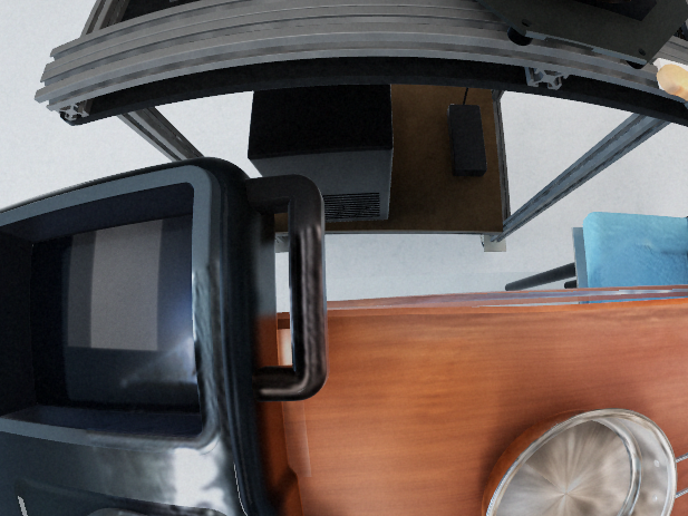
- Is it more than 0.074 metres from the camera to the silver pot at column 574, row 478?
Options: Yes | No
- Yes
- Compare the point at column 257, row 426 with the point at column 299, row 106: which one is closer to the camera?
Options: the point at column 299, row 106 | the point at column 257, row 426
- the point at column 257, row 426
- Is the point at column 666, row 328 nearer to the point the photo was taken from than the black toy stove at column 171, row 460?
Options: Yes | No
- No
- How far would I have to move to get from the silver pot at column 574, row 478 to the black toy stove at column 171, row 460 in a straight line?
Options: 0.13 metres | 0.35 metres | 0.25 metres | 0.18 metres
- 0.18 metres
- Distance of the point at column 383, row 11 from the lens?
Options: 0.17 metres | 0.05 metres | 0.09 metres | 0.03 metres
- 0.17 metres
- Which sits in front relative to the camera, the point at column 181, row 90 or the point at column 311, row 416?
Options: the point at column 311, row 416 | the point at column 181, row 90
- the point at column 311, row 416
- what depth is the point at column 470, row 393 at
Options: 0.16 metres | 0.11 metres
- 0.16 metres
